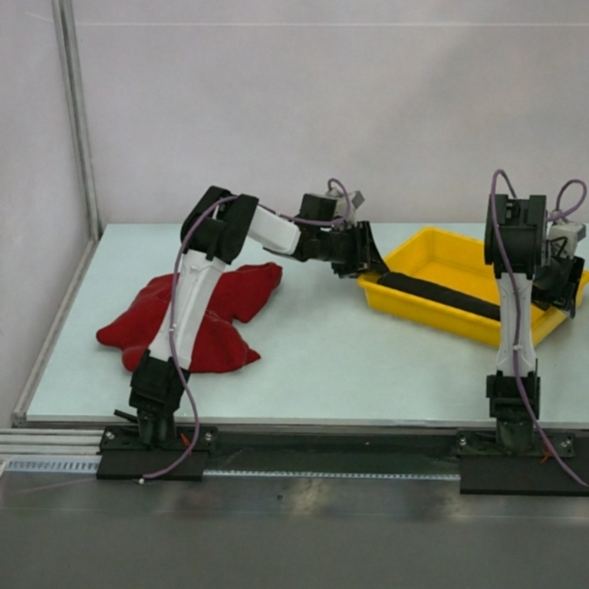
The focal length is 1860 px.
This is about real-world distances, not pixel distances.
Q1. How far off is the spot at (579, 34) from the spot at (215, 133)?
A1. Roughly 2.5 ft in a straight line.

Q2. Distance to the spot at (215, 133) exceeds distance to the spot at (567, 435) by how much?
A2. The gap is 2.1 ft.

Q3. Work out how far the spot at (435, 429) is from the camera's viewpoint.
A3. Roughly 10.7 ft from the viewpoint.

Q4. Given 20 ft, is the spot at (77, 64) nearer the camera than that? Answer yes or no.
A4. Yes.

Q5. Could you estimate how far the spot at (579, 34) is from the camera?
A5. I'd estimate 11.7 ft.

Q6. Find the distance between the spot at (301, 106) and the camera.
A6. The camera is 12.2 ft from the spot at (301, 106).

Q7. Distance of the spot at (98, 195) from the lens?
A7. 12.7 ft or so.

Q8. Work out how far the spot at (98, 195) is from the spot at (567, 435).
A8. Looks like 4.1 ft.

